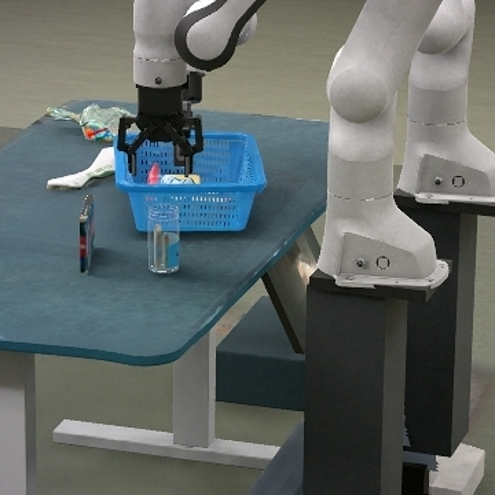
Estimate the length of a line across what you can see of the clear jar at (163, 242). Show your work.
Actual size ≈ 12.1 cm
Edges: (163, 203), (163, 273)
Size in pixels = 273 - 203 = 70 px
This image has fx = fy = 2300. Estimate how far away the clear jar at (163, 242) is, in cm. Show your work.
Distance from the camera = focal length * actual size / size in pixels = 2300 * 12.1 / 70 = 397.6 cm
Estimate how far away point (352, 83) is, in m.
3.697
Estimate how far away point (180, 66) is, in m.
3.804
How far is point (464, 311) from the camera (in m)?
4.424
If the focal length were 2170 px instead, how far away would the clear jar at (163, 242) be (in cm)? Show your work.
Distance from the camera = focal length * actual size / size in pixels = 2170 * 12.1 / 70 = 375.1 cm
